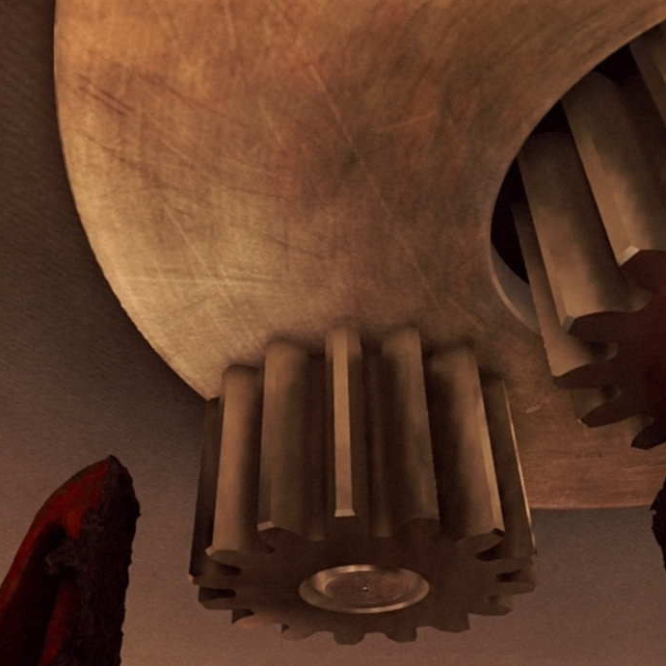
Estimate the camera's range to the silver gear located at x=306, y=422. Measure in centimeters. About 9.1 cm.
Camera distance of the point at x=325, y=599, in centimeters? Maybe 9.8 cm.
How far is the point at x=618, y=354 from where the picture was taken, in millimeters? I'd estimate 70 mm.
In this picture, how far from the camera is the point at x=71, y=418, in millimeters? The camera is 123 mm from the point at x=71, y=418.
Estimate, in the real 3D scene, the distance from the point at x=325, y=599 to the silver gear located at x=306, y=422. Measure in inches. About 1.0 in apart.
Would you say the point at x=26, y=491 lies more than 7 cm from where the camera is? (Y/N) Y.
